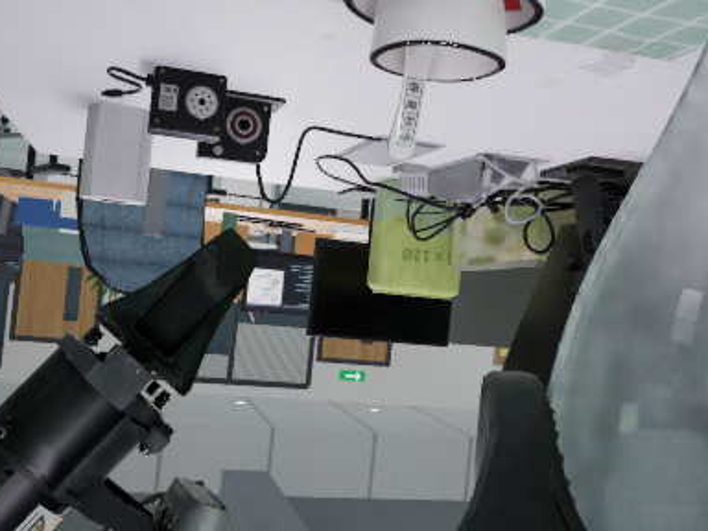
Is the point at (0, 467) located more distant from the camera compared to the white spoon seen at (413, 91)?
Answer: No
What's the z-distance of the point at (200, 37) from the camera? Tell me briefly.
Answer: It's roughly 0.802 m from the lens.
Judge whether the point at (633, 133) lies more than 3 m away from the camera.
Answer: No
the point at (104, 91) further than 2 m from cam
Answer: No
